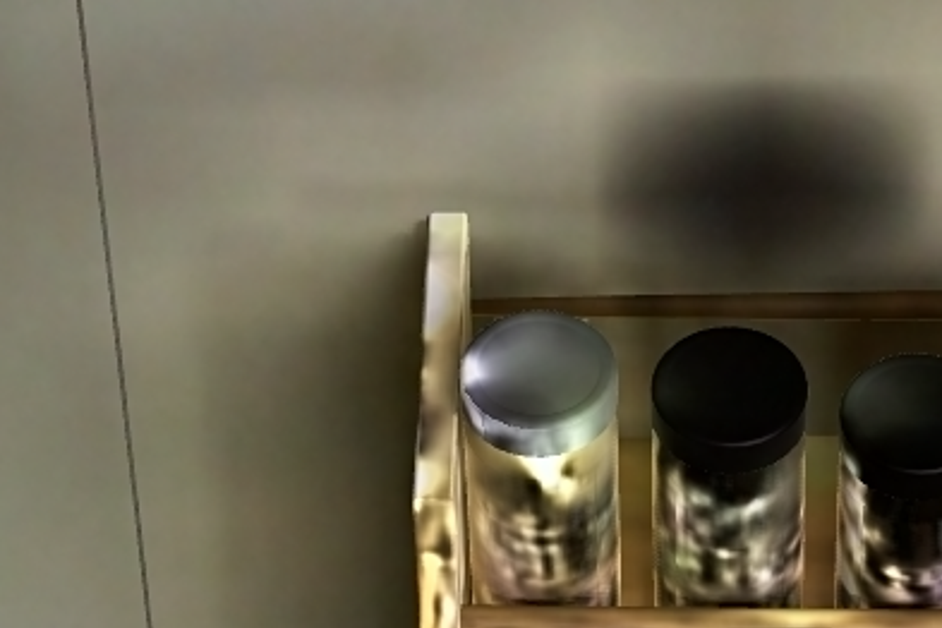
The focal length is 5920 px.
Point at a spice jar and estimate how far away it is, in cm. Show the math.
Location: (756, 514)
Endpoints: (652, 467), (805, 467)
Size in the image = 805 − 652 = 153 px
True size ≈ 4.2 cm
Distance from the camera = focal length × true size / size in the image = 5920 × 4.2 / 153 = 162.5 cm
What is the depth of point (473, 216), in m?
1.657
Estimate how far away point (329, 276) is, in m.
1.677
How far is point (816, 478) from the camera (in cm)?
172.0
